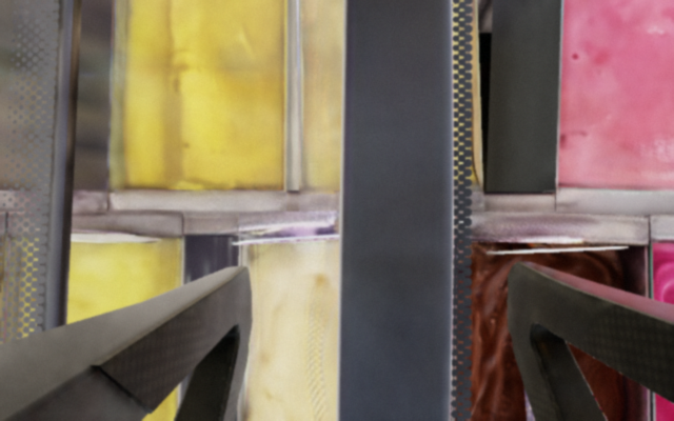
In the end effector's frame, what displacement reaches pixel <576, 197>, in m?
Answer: right 0.142 meters; down 0.050 meters; forward 0.175 meters
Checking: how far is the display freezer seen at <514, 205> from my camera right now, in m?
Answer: approx. 0.286 meters
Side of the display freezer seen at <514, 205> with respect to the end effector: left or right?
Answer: right
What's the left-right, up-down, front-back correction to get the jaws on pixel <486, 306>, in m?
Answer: right 0.096 meters; down 0.134 meters; forward 0.175 meters
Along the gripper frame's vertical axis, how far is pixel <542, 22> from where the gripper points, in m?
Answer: up 0.049 meters
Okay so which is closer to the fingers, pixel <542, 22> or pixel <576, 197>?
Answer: pixel <576, 197>
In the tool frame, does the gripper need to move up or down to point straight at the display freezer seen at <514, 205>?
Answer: down
